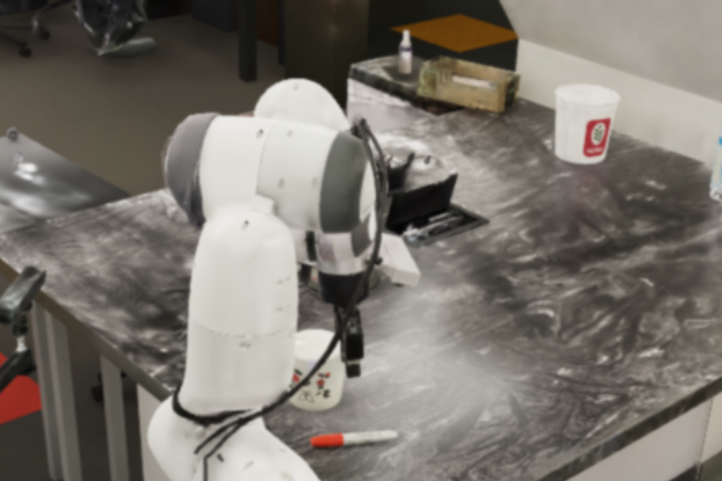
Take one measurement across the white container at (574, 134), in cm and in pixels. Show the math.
True size ≈ 13.8 cm
Endpoints: (555, 123), (611, 123)
Size in pixels = 611 − 555 = 56 px
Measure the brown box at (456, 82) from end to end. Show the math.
True size ≈ 27.9 cm
Endpoints: (419, 74), (517, 95)
Size in pixels = √((517 − 419)² + (95 − 74)²) = 100 px
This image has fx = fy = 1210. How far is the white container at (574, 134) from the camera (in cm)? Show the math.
Distance from the camera = focal length × true size ÷ size in pixels = 1210 × 13.8 ÷ 56 = 298.2 cm
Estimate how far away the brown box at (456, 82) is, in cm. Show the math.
Distance from the camera = focal length × true size ÷ size in pixels = 1210 × 27.9 ÷ 100 = 337.6 cm
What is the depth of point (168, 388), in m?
2.040
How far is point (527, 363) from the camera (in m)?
2.159
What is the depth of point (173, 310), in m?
2.274
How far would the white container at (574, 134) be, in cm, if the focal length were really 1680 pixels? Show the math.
Distance from the camera = focal length × true size ÷ size in pixels = 1680 × 13.8 ÷ 56 = 414.0 cm
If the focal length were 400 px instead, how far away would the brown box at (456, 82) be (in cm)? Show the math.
Distance from the camera = focal length × true size ÷ size in pixels = 400 × 27.9 ÷ 100 = 111.6 cm
